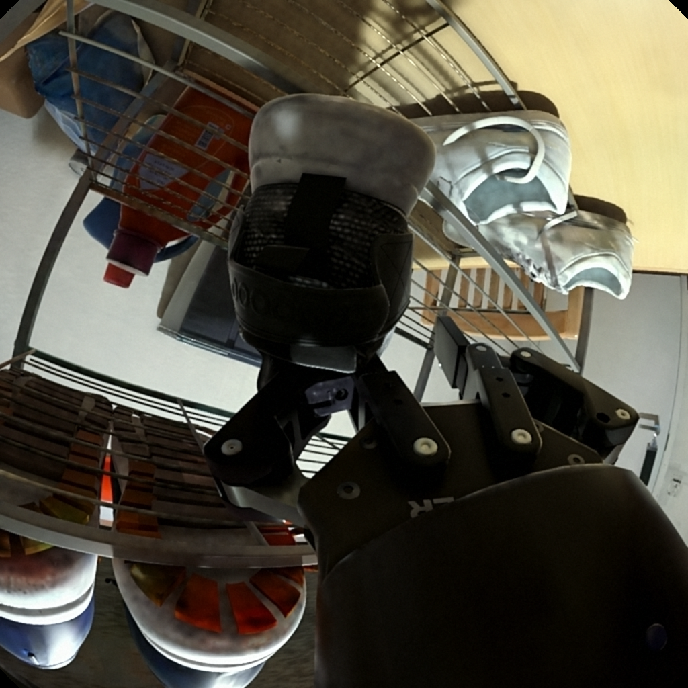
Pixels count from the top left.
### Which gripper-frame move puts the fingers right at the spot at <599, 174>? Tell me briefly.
Go 29.3cm right, 13.7cm up and 18.6cm forward.

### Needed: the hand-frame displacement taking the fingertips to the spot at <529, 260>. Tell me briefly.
Travel 21.9cm right, 0.4cm up and 22.8cm forward.

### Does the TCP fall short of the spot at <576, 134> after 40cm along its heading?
no

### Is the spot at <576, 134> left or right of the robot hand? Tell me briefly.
Right.

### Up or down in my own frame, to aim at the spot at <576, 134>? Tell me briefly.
Direction: up.

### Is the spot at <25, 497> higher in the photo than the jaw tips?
No.

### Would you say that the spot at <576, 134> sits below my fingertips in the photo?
No.

